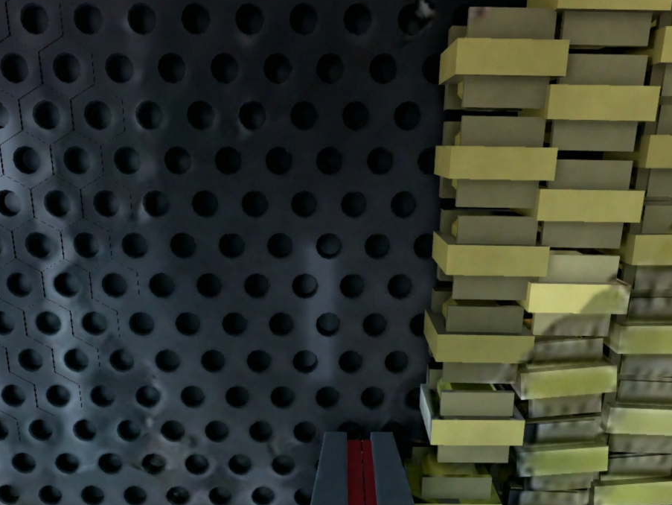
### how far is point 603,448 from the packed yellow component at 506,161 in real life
59 millimetres.

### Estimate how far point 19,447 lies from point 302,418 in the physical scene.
65 millimetres.

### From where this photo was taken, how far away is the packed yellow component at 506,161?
74 millimetres.

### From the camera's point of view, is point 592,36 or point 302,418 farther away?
Point 302,418.

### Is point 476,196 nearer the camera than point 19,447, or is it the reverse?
Point 476,196.

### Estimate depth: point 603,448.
87 millimetres.

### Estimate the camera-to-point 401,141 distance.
87 millimetres.

